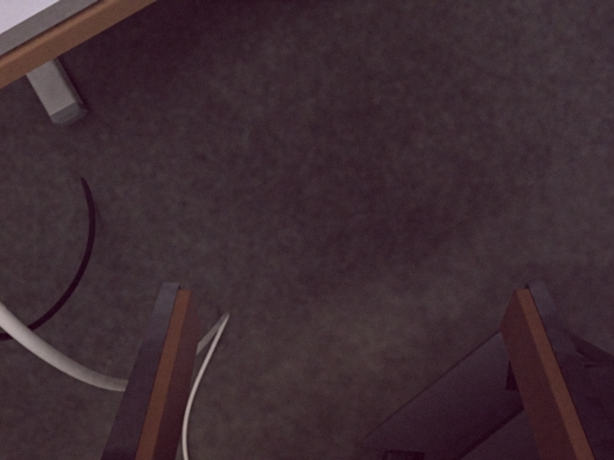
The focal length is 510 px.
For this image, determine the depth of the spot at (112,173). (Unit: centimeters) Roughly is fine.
85 cm
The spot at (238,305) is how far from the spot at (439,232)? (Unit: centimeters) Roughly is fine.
36 cm
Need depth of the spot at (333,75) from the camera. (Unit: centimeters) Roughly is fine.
83 cm
